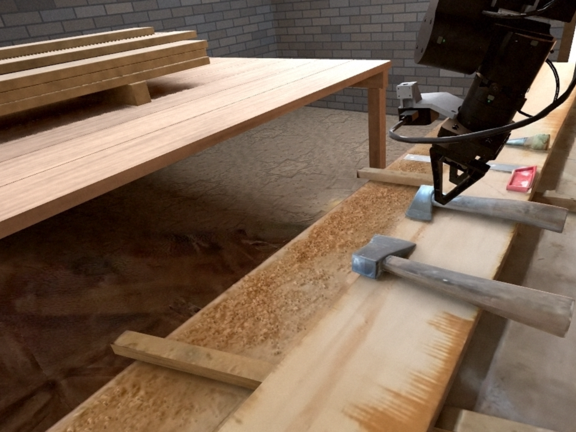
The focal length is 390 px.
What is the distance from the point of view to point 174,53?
6.821ft

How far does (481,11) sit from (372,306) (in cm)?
39.3

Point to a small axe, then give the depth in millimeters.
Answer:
[419, 206], 773 millimeters

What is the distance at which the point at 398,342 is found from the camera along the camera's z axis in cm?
50.7

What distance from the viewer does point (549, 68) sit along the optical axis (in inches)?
66.56

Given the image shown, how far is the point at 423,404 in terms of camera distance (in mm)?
428

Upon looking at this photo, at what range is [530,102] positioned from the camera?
1306mm

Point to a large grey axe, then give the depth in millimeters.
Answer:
(369, 262), 612 millimeters

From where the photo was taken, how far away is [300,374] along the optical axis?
0.49 m

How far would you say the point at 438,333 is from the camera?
510mm

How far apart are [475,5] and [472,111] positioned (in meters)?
0.11

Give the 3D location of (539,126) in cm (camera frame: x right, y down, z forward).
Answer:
(73.3, -26.1, 110.1)

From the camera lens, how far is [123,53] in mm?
2004

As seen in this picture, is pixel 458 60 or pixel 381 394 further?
pixel 381 394

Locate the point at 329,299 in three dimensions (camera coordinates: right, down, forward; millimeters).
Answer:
(72, 144, 672)

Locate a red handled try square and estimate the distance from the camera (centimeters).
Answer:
(525,180), 82.0 centimeters

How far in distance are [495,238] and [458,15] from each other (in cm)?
43.4

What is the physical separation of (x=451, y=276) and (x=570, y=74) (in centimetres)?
154.2

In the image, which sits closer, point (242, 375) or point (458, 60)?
point (458, 60)

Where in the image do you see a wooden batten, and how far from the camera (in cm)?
[568,203], 79.4 cm
